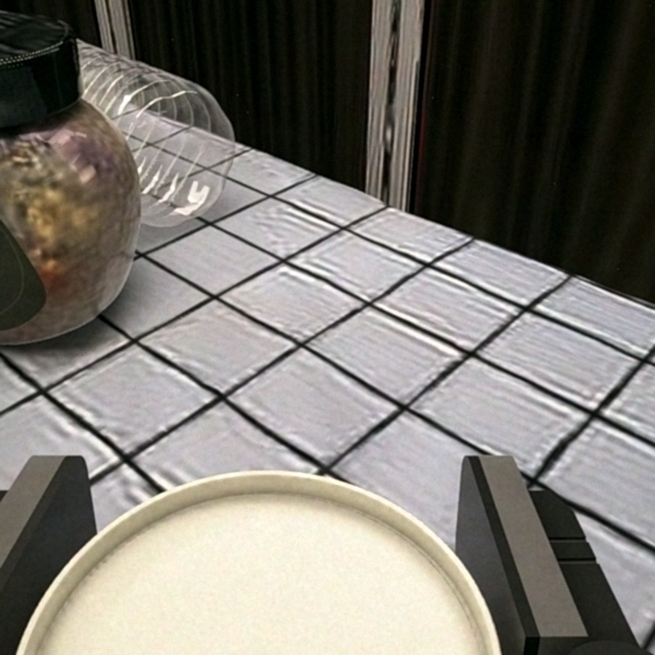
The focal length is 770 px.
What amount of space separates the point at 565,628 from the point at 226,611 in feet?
0.126

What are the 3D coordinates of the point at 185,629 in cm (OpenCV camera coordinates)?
(-1.6, 3.5, 8.9)

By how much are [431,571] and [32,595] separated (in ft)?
0.163

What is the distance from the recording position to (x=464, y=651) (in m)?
0.088

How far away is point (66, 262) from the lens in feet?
0.813

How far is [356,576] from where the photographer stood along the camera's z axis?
0.095m

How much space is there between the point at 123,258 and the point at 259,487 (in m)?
0.188

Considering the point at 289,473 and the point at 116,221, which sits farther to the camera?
the point at 116,221

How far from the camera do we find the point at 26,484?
0.105 meters

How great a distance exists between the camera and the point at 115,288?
11.11 inches

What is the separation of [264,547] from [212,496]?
1.1cm

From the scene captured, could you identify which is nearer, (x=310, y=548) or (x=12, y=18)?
(x=310, y=548)

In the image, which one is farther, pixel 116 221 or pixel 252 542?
pixel 116 221

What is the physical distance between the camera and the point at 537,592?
0.283 feet

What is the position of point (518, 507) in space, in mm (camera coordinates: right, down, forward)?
(25, 23, 100)

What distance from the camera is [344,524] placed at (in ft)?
0.333

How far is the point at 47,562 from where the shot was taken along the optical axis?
10.0cm
